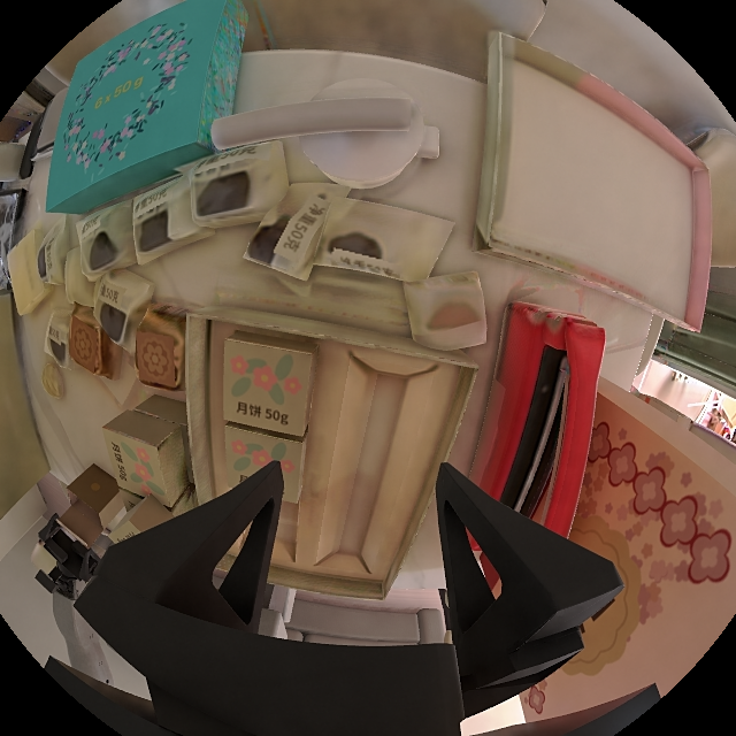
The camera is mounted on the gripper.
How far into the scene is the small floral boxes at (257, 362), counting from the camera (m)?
0.272 m
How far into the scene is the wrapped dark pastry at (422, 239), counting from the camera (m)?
0.279 m
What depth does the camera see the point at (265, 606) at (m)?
0.479 m
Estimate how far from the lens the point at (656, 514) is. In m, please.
0.134 m
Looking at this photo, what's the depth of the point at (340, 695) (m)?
0.025 m
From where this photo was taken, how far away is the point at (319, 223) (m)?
0.259 m
